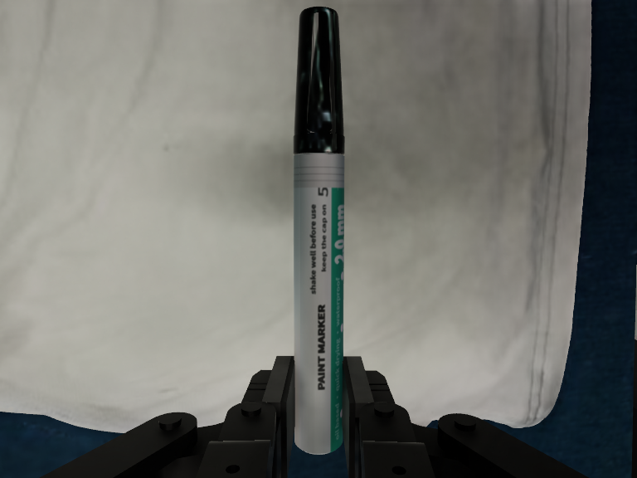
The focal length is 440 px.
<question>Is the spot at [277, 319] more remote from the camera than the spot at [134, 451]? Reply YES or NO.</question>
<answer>YES</answer>
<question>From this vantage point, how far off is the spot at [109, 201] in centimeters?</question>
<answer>about 25.8 centimeters</answer>
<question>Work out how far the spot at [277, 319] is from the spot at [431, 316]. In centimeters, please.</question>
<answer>about 9.3 centimeters</answer>
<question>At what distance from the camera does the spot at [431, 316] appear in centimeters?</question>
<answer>about 26.3 centimeters</answer>
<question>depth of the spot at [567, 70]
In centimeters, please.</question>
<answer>about 25.1 centimeters</answer>
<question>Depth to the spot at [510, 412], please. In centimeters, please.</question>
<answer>about 26.7 centimeters</answer>
